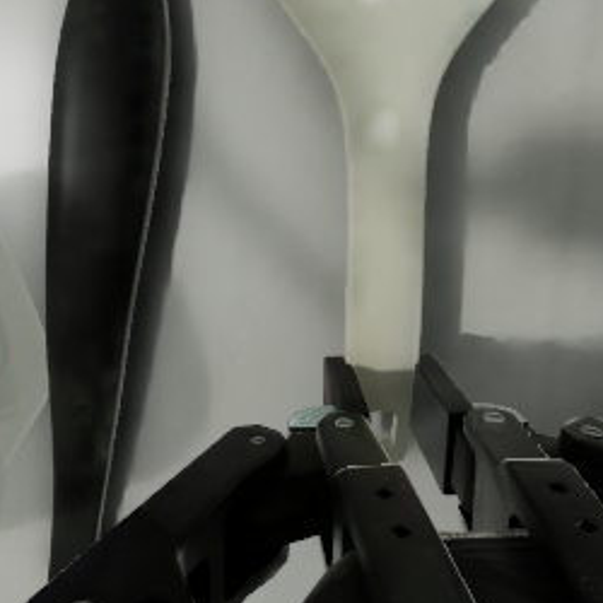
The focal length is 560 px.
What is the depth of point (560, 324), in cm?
19.6
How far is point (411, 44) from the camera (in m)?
0.154
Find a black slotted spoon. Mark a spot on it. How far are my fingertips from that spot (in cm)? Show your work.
Where the fingertips would meet: at (377, 387), depth ≈ 16.7 cm
Black slotted spoon: at (92, 220), depth ≈ 16.9 cm
Ahead = object depth − fingertip depth = 16.9 − 16.7 = 0.2 cm
Right of the fingertips ≈ -8.5 cm
Down from the fingertips ≈ -4.9 cm
Straight-line distance = √(ahead² + right² + down²) = √(0.2² + (-8.5)² + (-4.9)²) = 9.8 cm
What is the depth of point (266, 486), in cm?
10.9
